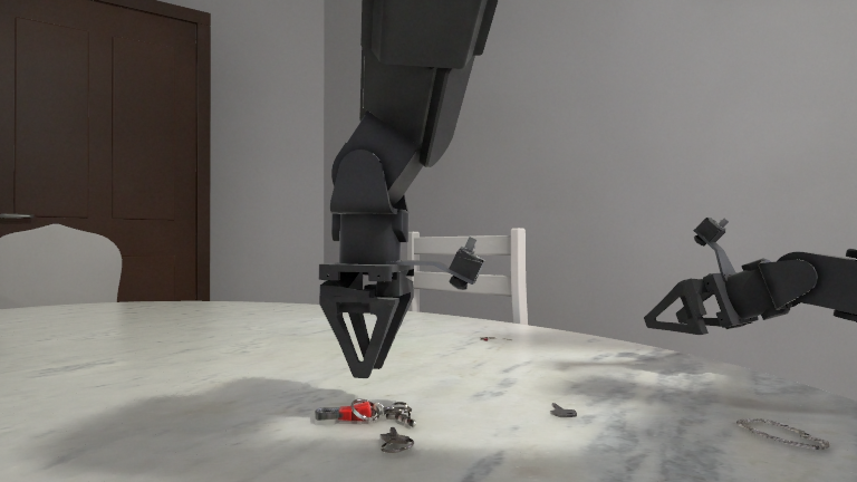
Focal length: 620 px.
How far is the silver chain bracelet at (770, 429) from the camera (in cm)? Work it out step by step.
Physical size ~ 8.1 cm
Opposite edges: (738, 419), (829, 447)
Size in pixels = sqrt((829 - 738)**2 + (447 - 419)**2) = 95 px
Distance from the camera = focal length * physical size / size in pixels = 620 * 8.1 / 95 = 52.9 cm
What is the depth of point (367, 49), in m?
0.468
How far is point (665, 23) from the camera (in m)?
2.094
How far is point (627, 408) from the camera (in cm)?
61.0
